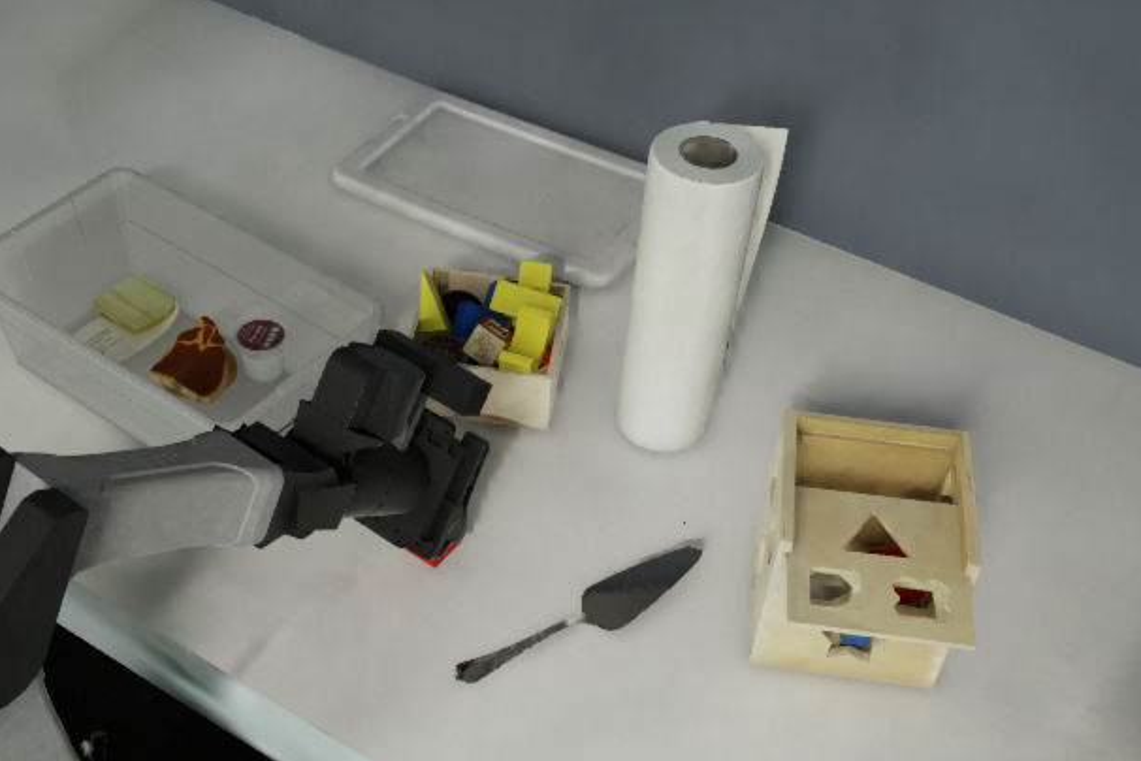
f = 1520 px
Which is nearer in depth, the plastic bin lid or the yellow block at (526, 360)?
the yellow block

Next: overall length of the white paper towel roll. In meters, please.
0.29 m

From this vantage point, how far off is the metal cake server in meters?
1.22 m

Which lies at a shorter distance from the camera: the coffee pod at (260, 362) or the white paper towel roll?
the white paper towel roll

